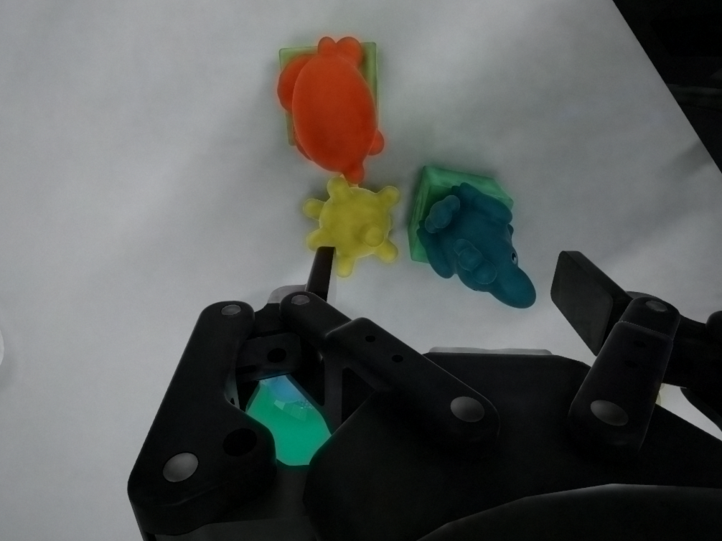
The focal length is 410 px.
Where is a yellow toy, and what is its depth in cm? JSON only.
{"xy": [347, 224], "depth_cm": 27.1}
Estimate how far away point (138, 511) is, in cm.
6.5
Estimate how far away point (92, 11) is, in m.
0.274
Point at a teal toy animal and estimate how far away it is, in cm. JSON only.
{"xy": [463, 245], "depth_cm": 20.9}
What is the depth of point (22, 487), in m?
0.497
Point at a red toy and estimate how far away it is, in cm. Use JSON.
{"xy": [328, 87], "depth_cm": 16.5}
